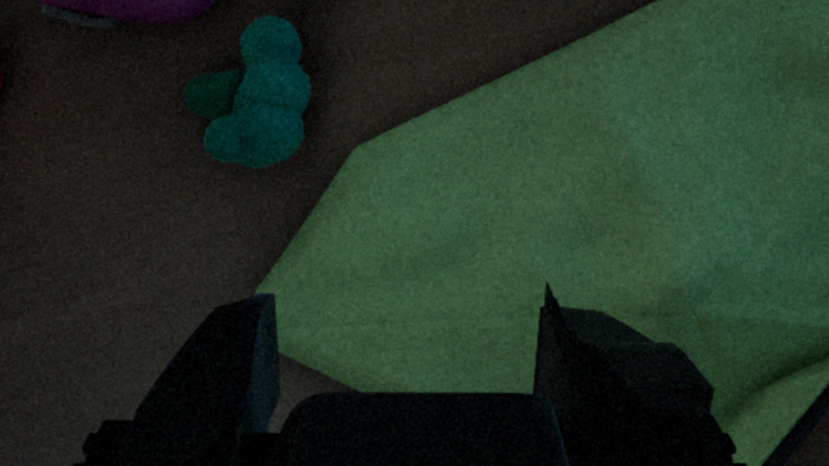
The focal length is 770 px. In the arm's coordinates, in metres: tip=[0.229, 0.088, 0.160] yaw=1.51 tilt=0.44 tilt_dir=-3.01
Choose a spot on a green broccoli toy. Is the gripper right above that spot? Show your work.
Green broccoli toy: pixel (270, 133)
Spot straight below the gripper: (426, 282)
Error right in the image ≈ -0.055 m
Error up in the image ≈ 0.055 m
Image right, in the arm's axes = (cos(yaw), sin(yaw)) = (cos(1.51), sin(1.51)) = (0.061, 0.998)
Image up, in the arm's axes = (-sin(yaw), cos(yaw)) = (-0.998, 0.061)
Move = error right × image right + error up × image up = -0.055 × (0.061, 0.998) + 0.055 × (-0.998, 0.061) = (-0.058, -0.052) m
Target = tip + move = (0.229, 0.088) + (-0.058, -0.052) = (0.171, 0.036) m
Distance to move = √((-0.058)² + (-0.052)²) = 0.078 m
Lined up (within 0.02 m)? 0.078 ≥ 0.02, so no
